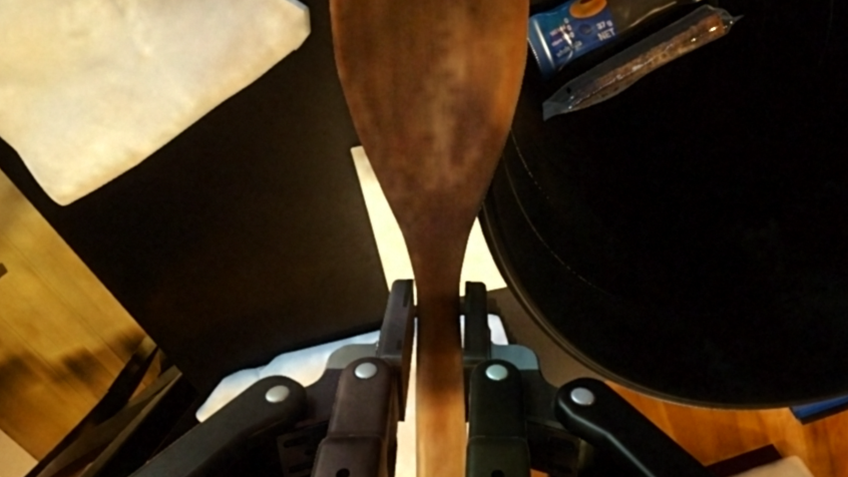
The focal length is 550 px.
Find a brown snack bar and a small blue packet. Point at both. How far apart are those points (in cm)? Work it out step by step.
Brown snack bar: at (661, 47), depth: about 41.4 cm
Small blue packet: at (552, 42), depth: about 42.3 cm
Gap across the image: about 8.0 cm
Depth gap = 42.3 - 41.4 = 0.9 cm
Straight-line distance = sqrt(gap across the image^2 + depth gap^2) = sqrt(8.0^2 + 0.9^2) = 8.1 cm
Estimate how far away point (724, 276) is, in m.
0.32
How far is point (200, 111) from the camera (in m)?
0.43
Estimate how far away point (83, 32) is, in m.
0.40
